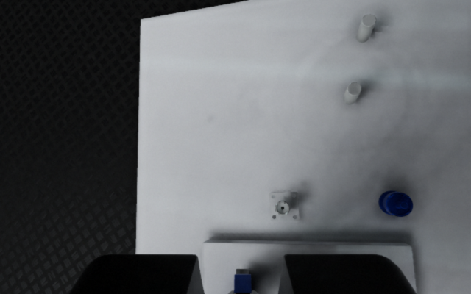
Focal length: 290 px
**Question:** The stepped blue cylinder at [393, 201] length?
**Answer:** 1.8 cm

**Question:** Please work out how wide the stepped blue cylinder at [393, 201] is.
**Answer:** 1.2 cm

